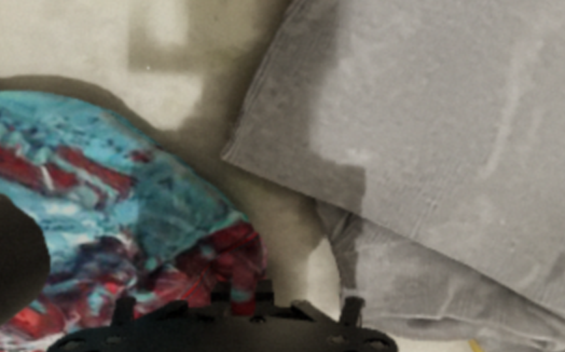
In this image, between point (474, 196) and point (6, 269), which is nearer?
point (6, 269)

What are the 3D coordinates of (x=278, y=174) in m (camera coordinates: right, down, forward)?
(-0.002, 0.000, 0.136)

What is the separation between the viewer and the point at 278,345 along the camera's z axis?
91 millimetres

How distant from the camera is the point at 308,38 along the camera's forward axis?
136 mm

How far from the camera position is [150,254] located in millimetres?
149

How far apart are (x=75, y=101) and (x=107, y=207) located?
4.3cm

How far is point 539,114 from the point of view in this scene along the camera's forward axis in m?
0.14

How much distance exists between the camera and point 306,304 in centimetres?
13.0

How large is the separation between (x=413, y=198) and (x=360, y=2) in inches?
2.85

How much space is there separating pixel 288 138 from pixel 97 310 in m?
0.11

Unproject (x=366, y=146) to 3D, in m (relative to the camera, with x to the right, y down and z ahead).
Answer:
(0.031, -0.011, 0.140)

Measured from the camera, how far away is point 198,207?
0.485 ft

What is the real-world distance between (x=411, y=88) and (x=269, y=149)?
5.6 cm

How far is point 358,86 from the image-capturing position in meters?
0.14

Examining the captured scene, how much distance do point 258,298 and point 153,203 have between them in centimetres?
5.7

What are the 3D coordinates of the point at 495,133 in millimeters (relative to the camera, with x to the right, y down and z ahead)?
(77, -15, 136)

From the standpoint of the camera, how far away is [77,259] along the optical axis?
0.15 metres

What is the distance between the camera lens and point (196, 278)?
0.16 metres

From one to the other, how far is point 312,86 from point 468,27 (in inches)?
2.25

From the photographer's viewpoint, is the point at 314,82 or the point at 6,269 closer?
the point at 6,269

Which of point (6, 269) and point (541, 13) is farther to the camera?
point (541, 13)
